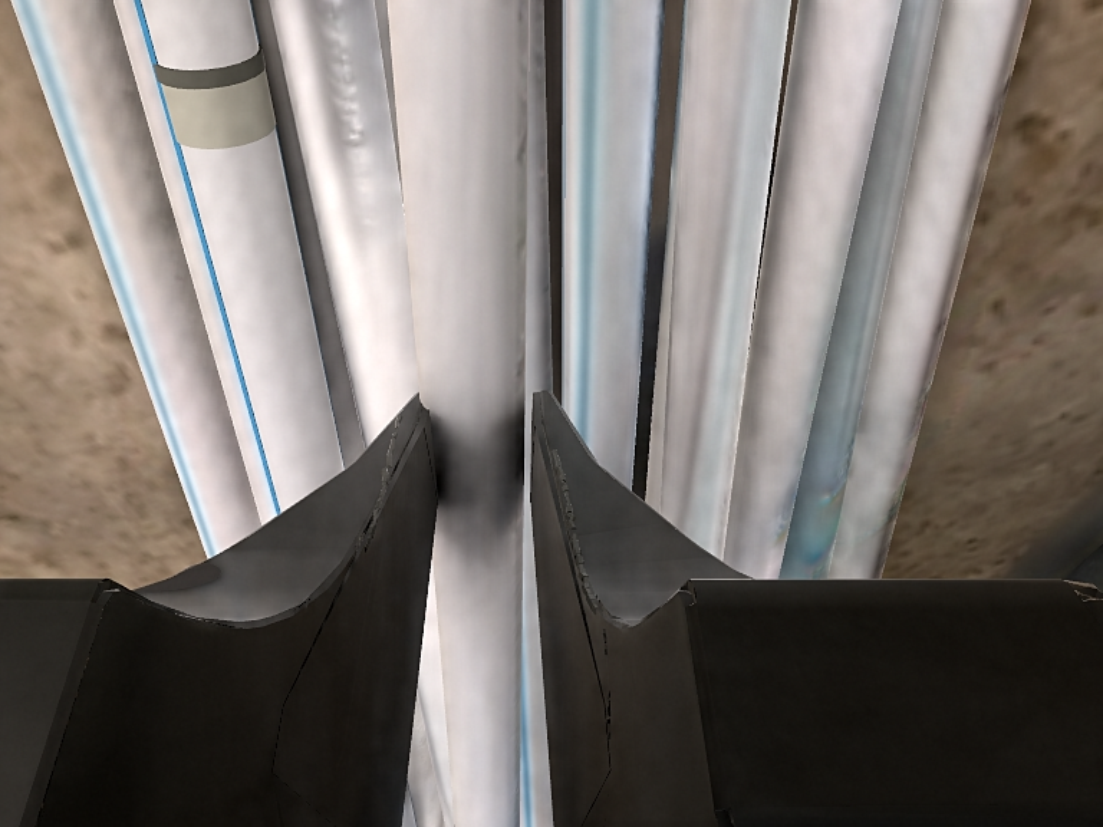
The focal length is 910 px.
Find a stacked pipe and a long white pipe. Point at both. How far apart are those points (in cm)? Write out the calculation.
Stacked pipe: at (625, 119), depth ~ 15.0 cm
Long white pipe: at (286, 409), depth ~ 18.5 cm
Difference in the image plane ~ 8.2 cm
Depth difference = 18.5 - 15.0 = 3.5 cm
Distance = sqrt(difference in the image plane**2 + depth difference**2) = sqrt(8.2**2 + 3.5**2) = 8.9 cm
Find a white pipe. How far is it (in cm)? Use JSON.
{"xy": [478, 404], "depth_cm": 13.3}
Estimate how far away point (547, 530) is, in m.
0.11
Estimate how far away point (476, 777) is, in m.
0.20
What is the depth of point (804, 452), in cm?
21.7
